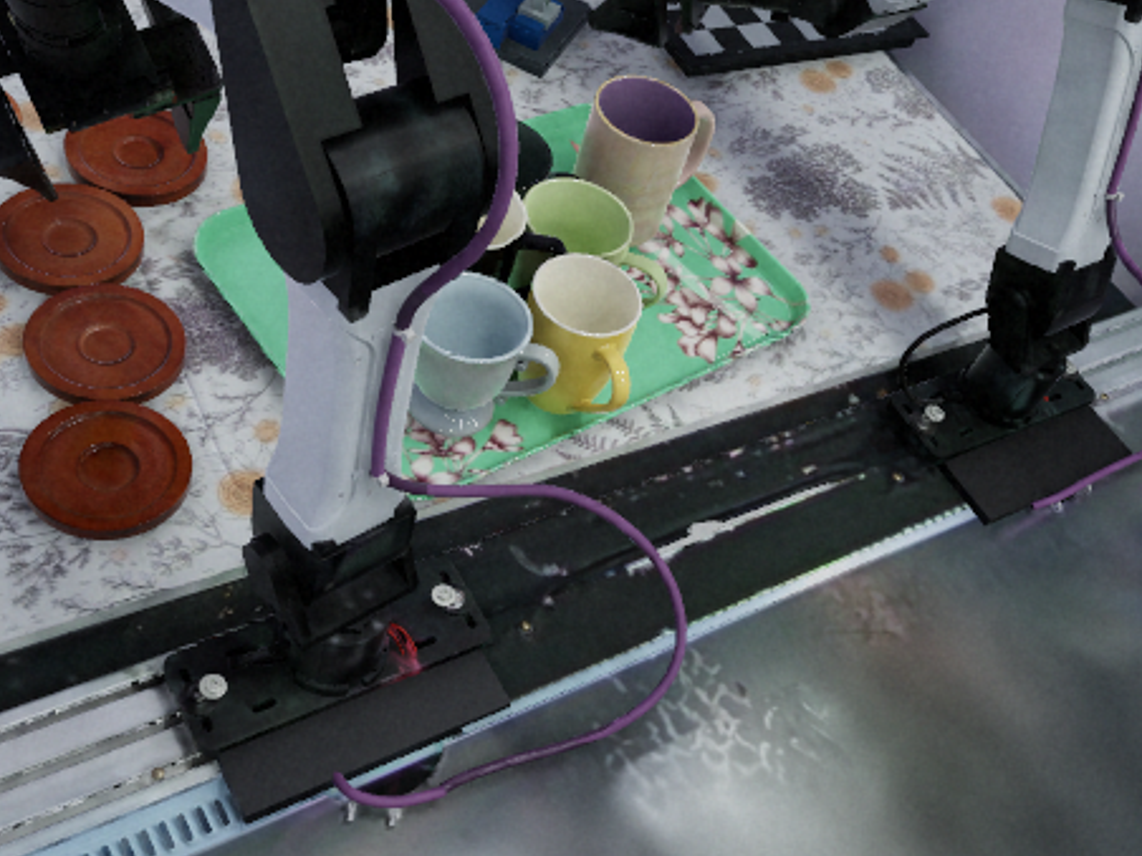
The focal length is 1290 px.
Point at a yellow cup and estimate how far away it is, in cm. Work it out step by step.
Location: (602, 296)
Edges: (583, 255), (583, 414)
Apparent size = 414 - 255 = 159 px
Physical size ≈ 11.6 cm
Depth = focal length × physical size / apparent size = 1290 × 11.6 / 159 = 94.1 cm
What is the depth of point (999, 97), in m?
1.38
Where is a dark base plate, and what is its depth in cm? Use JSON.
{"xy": [534, 59], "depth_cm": 121.8}
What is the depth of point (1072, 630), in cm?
98.3
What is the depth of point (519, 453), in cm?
95.4
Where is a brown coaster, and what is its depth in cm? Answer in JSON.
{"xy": [46, 258], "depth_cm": 95.3}
